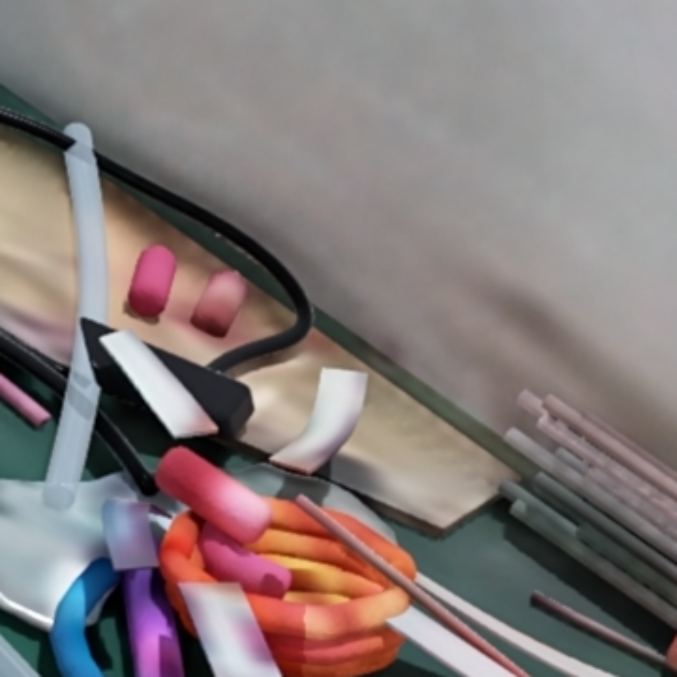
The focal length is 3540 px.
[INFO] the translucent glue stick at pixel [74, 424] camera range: 0.776 meters
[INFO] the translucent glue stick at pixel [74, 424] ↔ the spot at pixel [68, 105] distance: 0.156 meters
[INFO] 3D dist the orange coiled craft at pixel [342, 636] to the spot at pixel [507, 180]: 0.166 meters
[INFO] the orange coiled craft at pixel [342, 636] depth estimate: 0.725 meters
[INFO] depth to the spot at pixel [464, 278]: 0.864 meters
